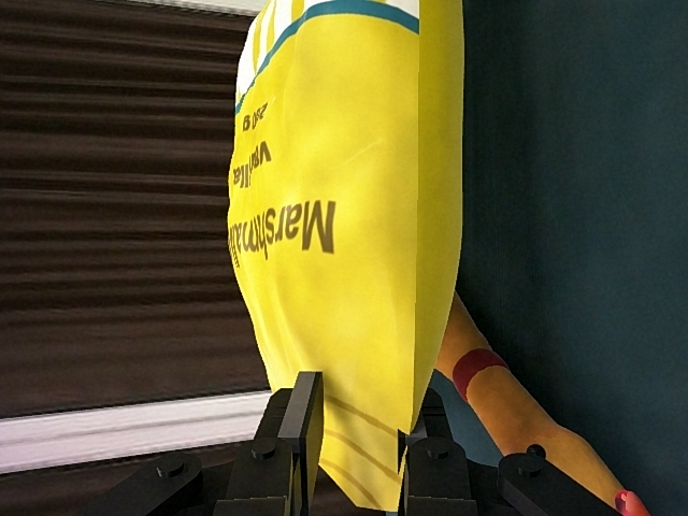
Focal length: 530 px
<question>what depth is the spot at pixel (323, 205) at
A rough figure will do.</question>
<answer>Approximately 6 in.</answer>
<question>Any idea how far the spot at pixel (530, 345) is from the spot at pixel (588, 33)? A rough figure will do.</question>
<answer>About 4 in, straight-line.</answer>
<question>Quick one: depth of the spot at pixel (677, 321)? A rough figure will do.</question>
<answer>Depth: 5 in.</answer>
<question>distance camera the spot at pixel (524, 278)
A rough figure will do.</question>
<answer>8 in from the camera.</answer>
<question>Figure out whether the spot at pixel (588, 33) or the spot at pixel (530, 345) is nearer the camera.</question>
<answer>The spot at pixel (588, 33) is nearer.</answer>
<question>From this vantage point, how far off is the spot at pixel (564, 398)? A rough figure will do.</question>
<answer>The depth is 7 in.</answer>
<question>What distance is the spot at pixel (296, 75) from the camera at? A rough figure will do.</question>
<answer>I'd say 7 in.</answer>
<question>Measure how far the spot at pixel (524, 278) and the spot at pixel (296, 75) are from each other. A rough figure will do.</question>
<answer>About 5 in.</answer>
